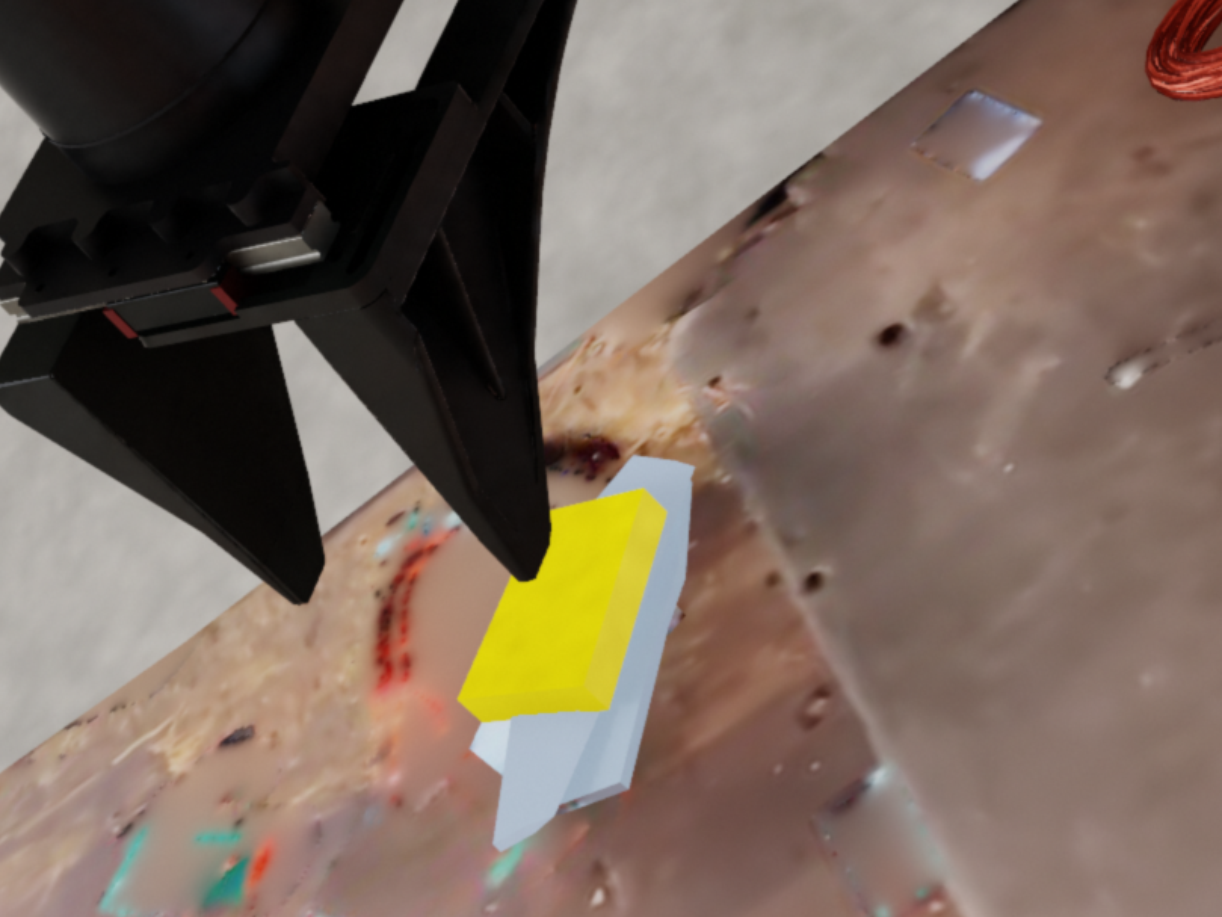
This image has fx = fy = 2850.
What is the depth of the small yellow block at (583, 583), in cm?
63.9
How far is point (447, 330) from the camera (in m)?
0.532
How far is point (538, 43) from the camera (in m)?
0.545
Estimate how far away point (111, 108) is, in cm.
51.0
